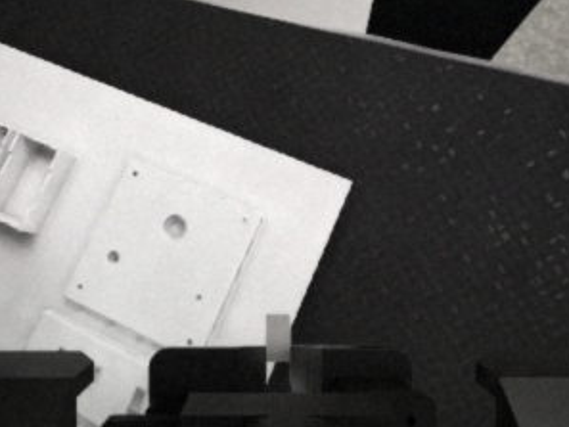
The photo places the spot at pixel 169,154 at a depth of 0.28 m.
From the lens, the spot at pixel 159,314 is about 0.25 m away.
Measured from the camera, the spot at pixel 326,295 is 0.26 m away.
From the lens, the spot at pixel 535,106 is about 0.27 m away.
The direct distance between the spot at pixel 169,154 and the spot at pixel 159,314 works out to 0.12 m.
